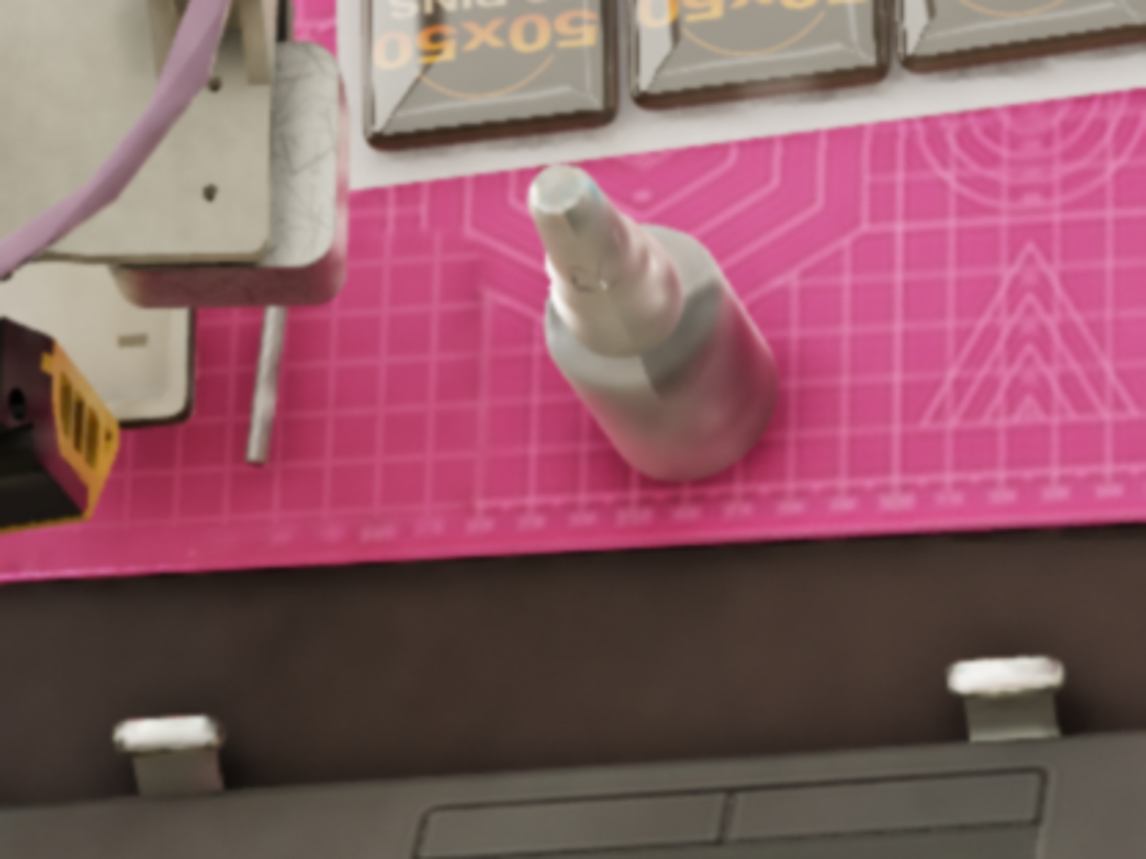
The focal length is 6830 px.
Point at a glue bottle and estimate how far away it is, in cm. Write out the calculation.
Location: (725, 403)
Edge pixels: (592, 412), (740, 305)
Size in the image = √((740 − 592)² + (412 − 305)²) = 183 px
Actual size ≈ 3.3 cm
Depth = focal length × actual size / size in the image = 6830 × 3.3 / 183 = 123.2 cm
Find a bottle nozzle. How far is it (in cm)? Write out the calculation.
Location: (571, 202)
Edge pixels: (551, 287), (645, 231)
Size in the image = √((645 − 551)² + (287 − 231)²) = 109 px
Actual size ≈ 1.9 cm
Depth = focal length × actual size / size in the image = 6830 × 1.9 / 109 = 119.1 cm
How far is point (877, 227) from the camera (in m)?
1.28
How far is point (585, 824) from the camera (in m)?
1.25
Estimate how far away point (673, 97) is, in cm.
129.8
